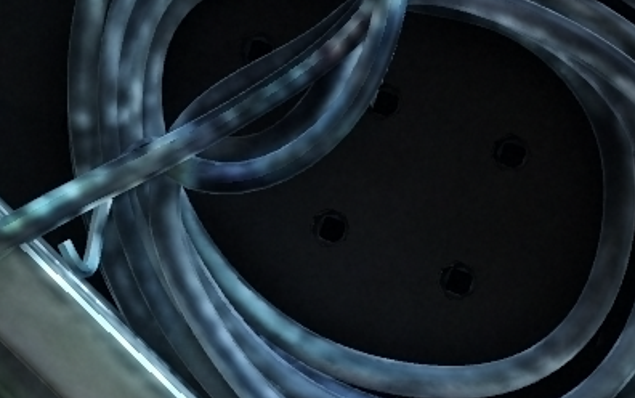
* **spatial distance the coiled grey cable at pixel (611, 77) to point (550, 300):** 44 millimetres
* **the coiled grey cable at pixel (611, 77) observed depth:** 553 millimetres
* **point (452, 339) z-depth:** 571 millimetres
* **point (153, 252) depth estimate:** 562 millimetres
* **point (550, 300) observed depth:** 569 millimetres
